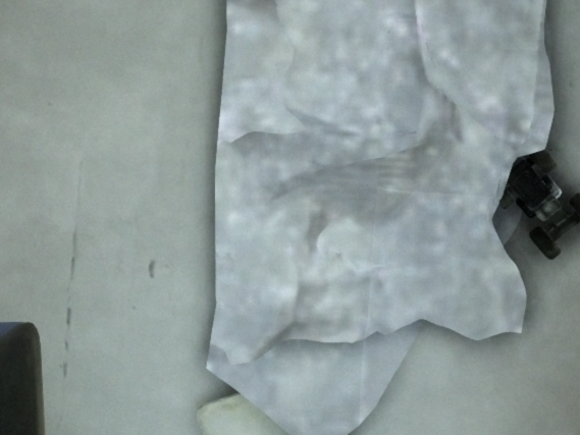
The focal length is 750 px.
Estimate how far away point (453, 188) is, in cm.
25.8
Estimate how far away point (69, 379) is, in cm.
28.4
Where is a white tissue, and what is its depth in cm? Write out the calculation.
Position in the image: (330, 253)
Endpoints: (216, 162), (508, 175)
Span in pixels = √((508 − 216)² + (175 − 162)²) = 292 px
Physical span ≈ 10.3 cm
Distance = focal length × physical span / span in pixels = 750 × 10.3 / 292 = 26.5 cm
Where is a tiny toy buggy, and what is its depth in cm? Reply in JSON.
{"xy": [534, 196], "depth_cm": 25.9}
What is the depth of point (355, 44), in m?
0.255
